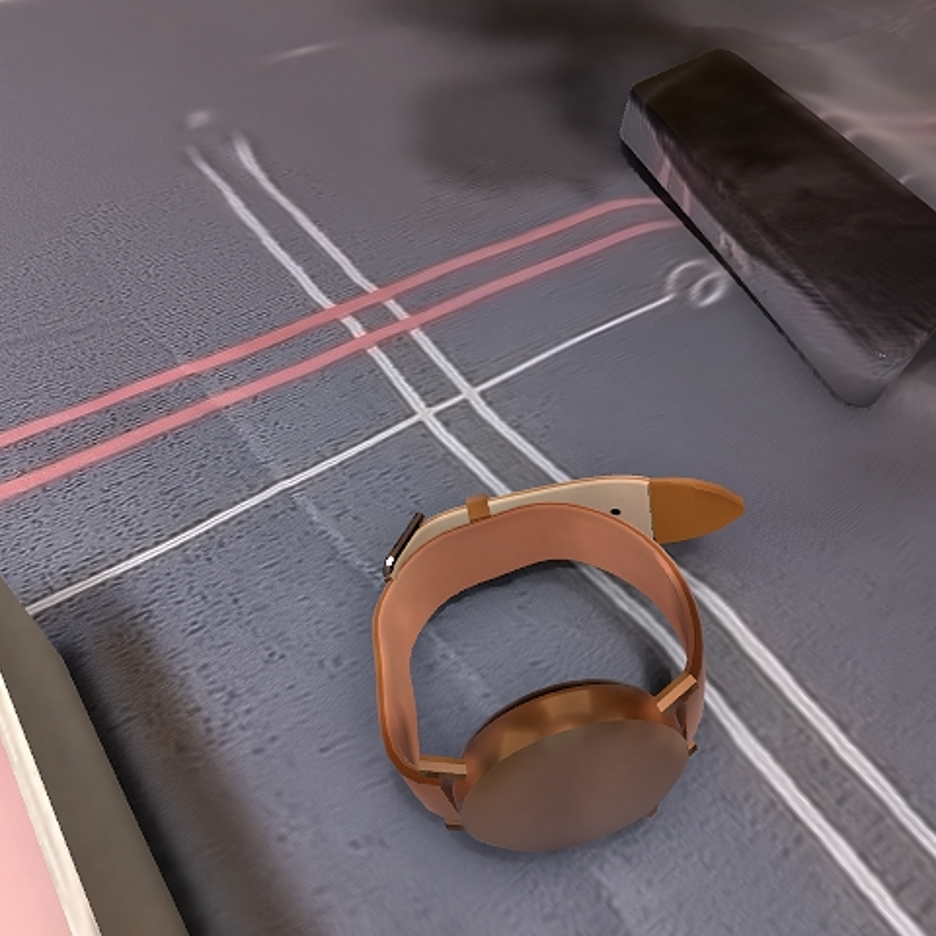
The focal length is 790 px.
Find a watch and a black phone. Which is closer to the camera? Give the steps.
Watch: pixel (556, 767), depth: about 10.9 cm
Black phone: pixel (884, 287), depth: about 20.8 cm
Depths: 10.9 < 20.8
Closer: watch
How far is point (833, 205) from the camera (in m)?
0.232
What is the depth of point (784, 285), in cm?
21.7
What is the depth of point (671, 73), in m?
0.284
